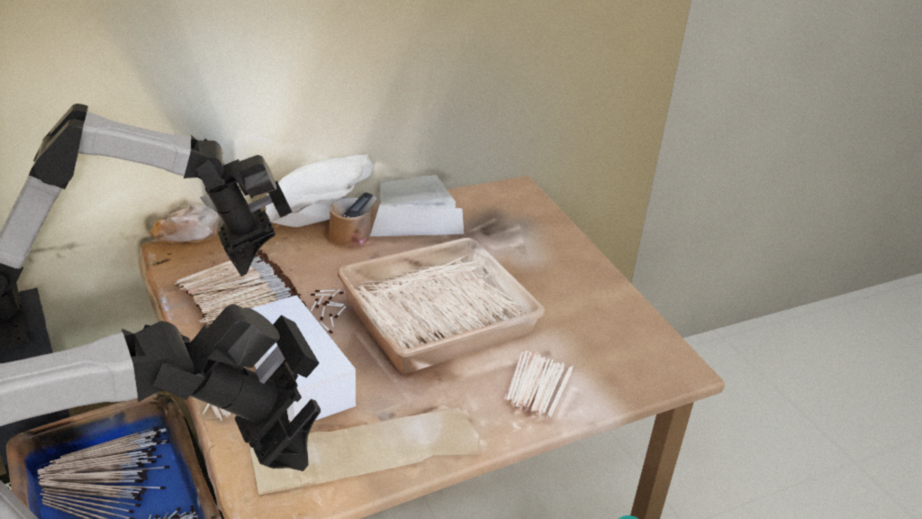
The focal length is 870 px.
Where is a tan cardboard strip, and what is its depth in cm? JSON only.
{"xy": [365, 449], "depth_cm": 144.7}
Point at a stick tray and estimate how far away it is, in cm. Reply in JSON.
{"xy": [440, 323], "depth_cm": 170.3}
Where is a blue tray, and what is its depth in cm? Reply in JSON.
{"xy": [49, 443], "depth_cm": 170.4}
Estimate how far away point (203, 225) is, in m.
1.908
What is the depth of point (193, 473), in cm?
163.1
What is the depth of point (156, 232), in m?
1.904
